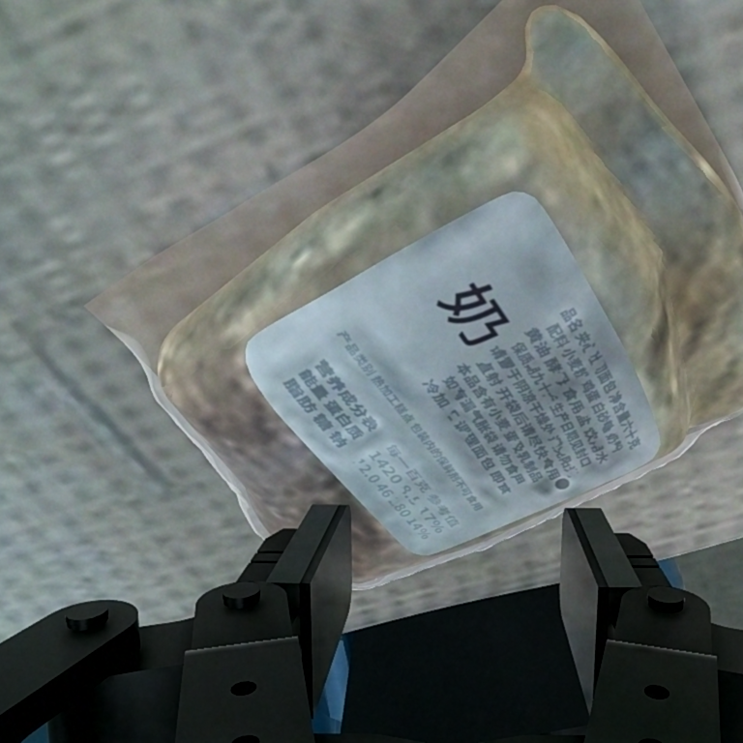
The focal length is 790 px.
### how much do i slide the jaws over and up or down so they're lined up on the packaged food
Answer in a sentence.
0.001 m to the right and 0.032 m up should do it.

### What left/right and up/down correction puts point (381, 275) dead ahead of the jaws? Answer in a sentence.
0.014 m to the left and 0.054 m up should do it.

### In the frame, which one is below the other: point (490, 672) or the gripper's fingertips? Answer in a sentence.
Point (490, 672) appears below the gripper's fingertips in the frame.

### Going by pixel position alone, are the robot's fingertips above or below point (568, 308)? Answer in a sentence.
In the 2D image, the robot's fingertips are below point (568, 308).

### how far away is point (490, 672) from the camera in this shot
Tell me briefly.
Estimated at 0.342 m.

